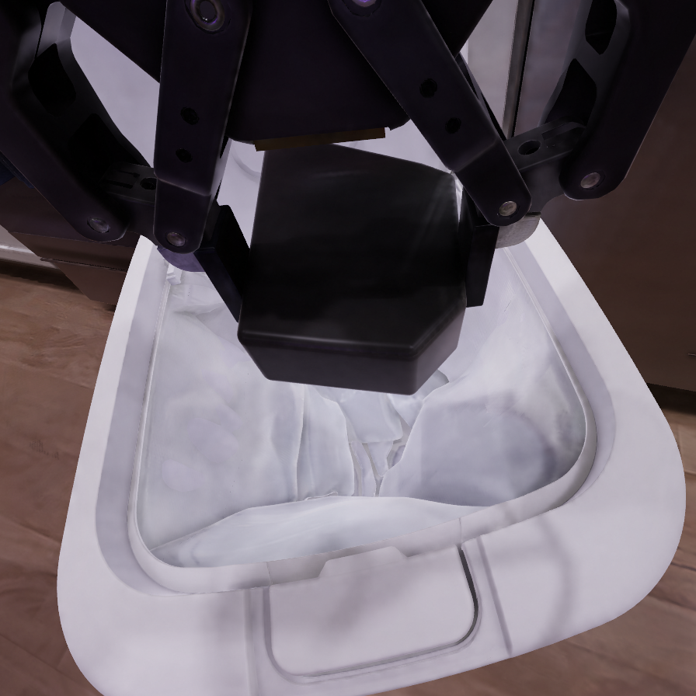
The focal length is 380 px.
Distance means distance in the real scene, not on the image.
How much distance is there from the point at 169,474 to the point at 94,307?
1.12m

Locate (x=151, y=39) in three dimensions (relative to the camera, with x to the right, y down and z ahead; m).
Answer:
(-0.036, -0.056, 0.068)

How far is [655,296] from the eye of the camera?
473 mm

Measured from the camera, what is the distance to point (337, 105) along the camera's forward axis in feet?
0.25

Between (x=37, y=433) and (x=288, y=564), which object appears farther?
(x=37, y=433)

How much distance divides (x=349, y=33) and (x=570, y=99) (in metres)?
0.06

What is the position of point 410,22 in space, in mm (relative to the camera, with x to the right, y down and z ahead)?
(10, -53, 59)

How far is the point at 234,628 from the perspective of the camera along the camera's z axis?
6.47 inches

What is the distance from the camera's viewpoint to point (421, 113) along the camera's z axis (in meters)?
0.07

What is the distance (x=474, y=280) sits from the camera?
0.12 meters

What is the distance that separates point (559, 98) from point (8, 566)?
3.739ft

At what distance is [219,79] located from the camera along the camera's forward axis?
67mm

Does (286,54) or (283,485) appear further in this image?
(283,485)

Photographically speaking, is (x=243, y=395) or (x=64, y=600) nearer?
(x=64, y=600)

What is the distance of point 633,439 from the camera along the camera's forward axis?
167 mm

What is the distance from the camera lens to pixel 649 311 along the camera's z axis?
0.50 metres

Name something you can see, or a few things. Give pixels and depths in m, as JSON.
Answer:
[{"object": "dark angular block", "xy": [330, 257], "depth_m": 0.130}]

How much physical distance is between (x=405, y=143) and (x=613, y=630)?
0.73 m
